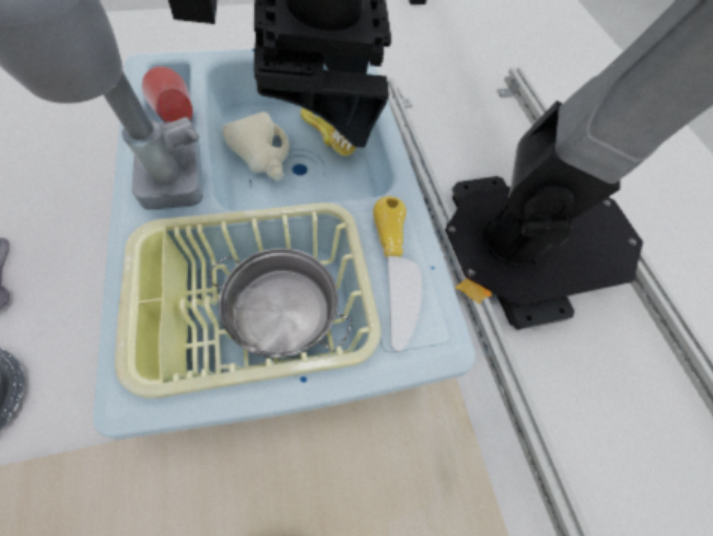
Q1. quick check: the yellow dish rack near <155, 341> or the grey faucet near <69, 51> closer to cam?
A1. the grey faucet

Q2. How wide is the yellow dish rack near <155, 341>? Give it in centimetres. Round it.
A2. 18 cm

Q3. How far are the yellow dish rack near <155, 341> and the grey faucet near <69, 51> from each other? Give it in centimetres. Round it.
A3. 21 cm

